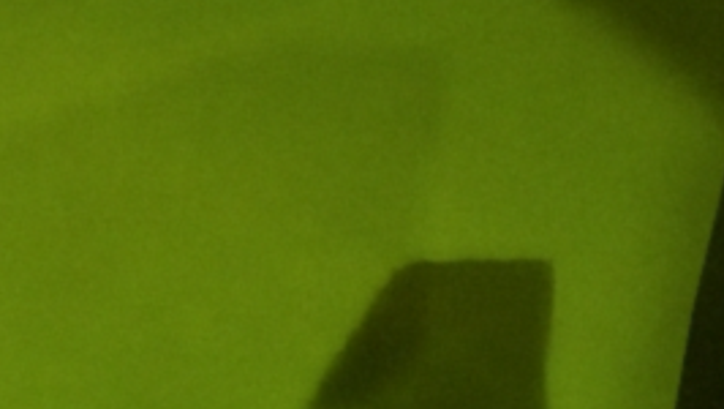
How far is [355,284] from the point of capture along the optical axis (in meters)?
0.098

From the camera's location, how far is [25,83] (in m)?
0.089

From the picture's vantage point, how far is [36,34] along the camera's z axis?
0.087 metres

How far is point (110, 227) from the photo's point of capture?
0.095m

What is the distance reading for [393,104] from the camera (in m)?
0.092

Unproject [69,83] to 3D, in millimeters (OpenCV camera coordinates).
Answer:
(-14, -6, 89)

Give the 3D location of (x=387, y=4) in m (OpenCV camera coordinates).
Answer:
(0.001, -0.009, 0.087)

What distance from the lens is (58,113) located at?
90 mm

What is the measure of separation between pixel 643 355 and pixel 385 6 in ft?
0.082

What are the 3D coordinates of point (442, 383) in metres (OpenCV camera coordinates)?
(0.004, 0.009, 0.101)

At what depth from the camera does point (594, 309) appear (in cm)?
9.9

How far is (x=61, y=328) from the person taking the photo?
0.098m

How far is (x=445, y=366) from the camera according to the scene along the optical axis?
101mm
